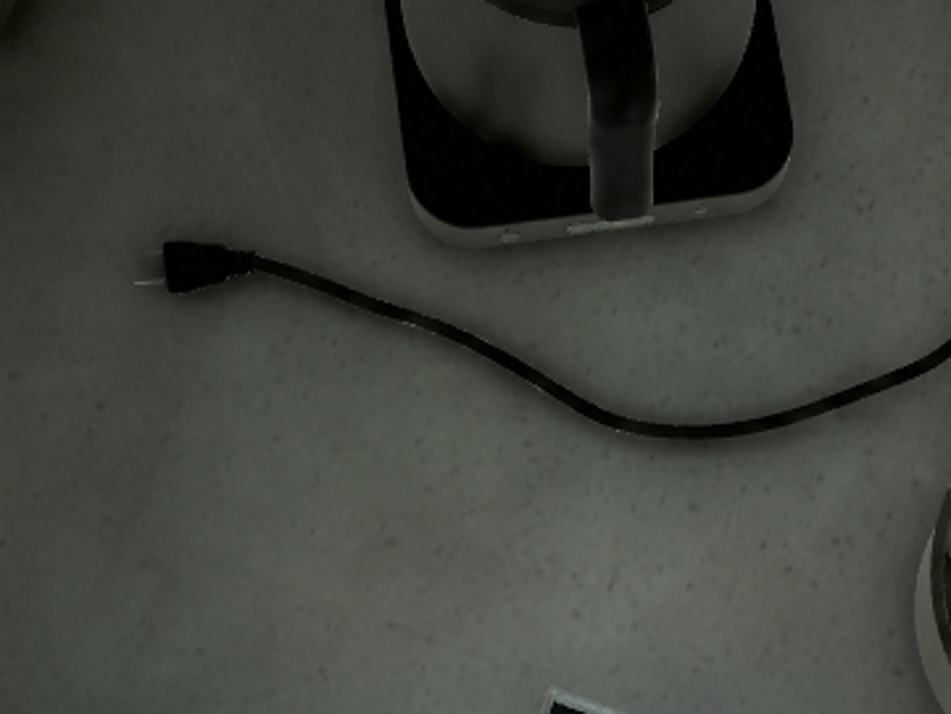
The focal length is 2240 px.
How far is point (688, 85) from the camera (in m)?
0.939
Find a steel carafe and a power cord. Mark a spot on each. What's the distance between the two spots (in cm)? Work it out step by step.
Steel carafe: pixel (541, 61), depth ≈ 88.8 cm
Power cord: pixel (201, 262), depth ≈ 99.1 cm
Gap across the image ≈ 17.4 cm
Depth gap = 99.1 − 88.8 = 10.3 cm
Total distance = √(gap across the image² + depth gap²) = √(17.4² + 10.3²) = 20.2 cm
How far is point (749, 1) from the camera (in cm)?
95.5
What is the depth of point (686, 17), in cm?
88.4
